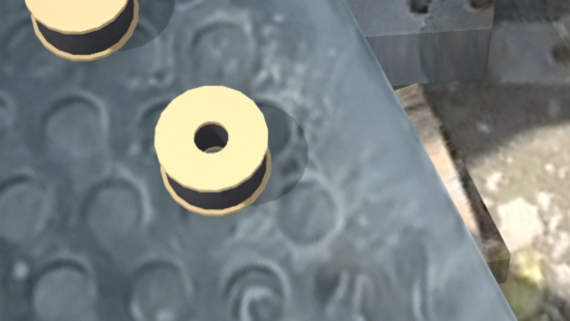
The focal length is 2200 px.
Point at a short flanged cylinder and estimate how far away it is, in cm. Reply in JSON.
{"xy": [209, 109], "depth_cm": 50.4}
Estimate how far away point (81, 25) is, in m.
0.51
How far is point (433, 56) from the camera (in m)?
1.54
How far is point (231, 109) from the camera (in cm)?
50.4
